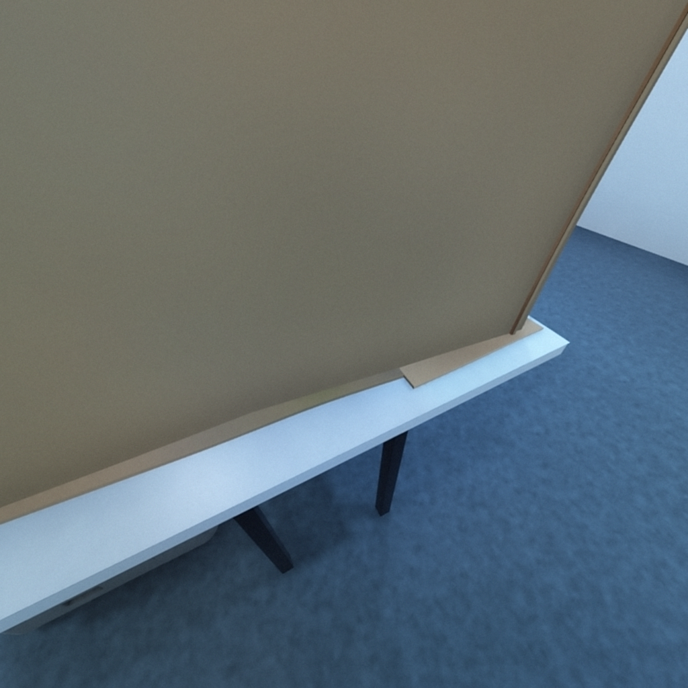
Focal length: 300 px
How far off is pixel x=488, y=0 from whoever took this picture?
16.0 centimetres
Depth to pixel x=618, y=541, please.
86.2 centimetres
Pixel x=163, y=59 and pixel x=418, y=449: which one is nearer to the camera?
pixel x=163, y=59
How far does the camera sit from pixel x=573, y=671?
68.3 centimetres
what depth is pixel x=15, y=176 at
14.0 centimetres
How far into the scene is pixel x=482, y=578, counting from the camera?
80.8 centimetres
